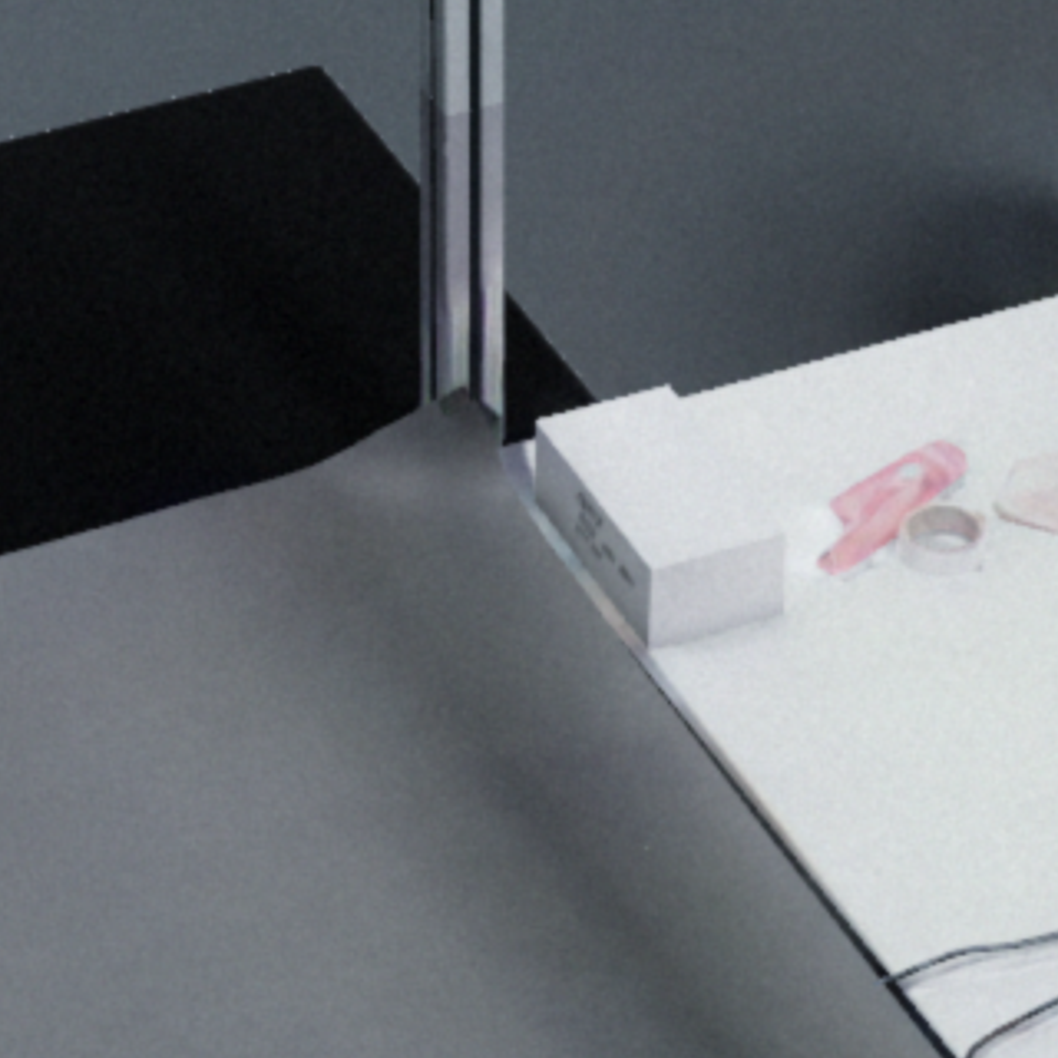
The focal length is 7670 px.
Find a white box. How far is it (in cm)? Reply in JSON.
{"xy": [643, 471], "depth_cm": 476.2}
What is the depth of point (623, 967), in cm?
445.8
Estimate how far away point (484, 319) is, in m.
4.832
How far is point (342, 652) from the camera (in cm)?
470.3
